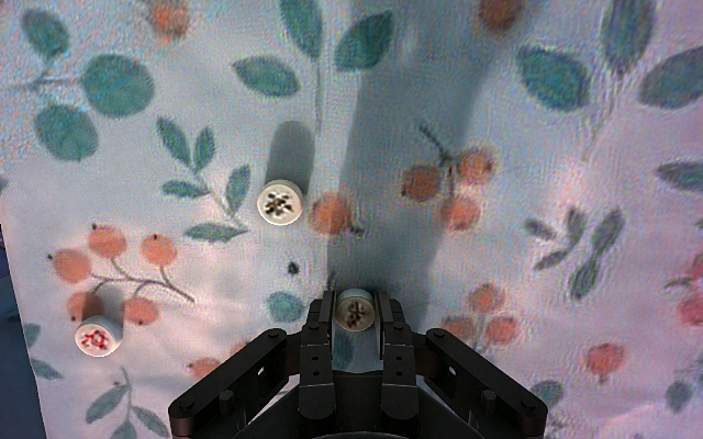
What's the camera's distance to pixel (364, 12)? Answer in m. ~0.183 metres.
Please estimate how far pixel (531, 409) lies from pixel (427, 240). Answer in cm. ~10.5 centimetres.
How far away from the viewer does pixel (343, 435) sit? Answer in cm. ~8.6 centimetres.
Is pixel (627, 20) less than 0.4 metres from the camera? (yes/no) Yes.
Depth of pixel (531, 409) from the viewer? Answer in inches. ~4.9 inches.
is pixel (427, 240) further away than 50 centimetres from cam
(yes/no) No.
